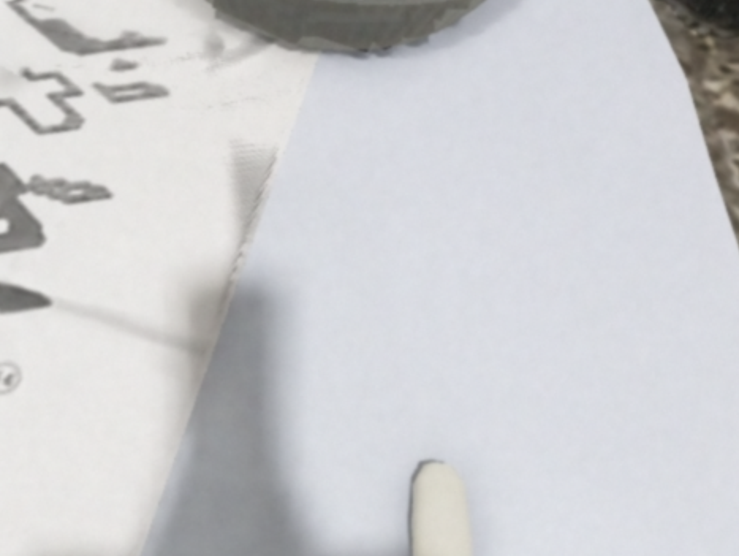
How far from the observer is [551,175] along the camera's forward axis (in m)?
0.249

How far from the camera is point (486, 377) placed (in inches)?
8.21

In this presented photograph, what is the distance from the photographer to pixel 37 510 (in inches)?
6.60

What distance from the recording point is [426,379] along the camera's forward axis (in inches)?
8.08

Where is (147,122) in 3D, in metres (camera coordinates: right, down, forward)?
(-0.065, -0.046, 0.234)

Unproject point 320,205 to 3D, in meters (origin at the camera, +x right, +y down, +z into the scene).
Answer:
(-0.015, -0.020, 0.229)

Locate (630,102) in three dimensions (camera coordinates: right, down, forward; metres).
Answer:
(0.074, -0.052, 0.264)

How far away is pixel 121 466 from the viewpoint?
177 mm

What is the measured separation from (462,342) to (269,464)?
59 millimetres

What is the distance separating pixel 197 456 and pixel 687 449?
114 mm

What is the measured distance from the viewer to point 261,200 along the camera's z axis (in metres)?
0.225

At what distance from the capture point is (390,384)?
0.203 meters

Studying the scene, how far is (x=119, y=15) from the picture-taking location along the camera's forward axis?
257 mm

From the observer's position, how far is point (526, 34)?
27.7cm

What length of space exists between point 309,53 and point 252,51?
18mm
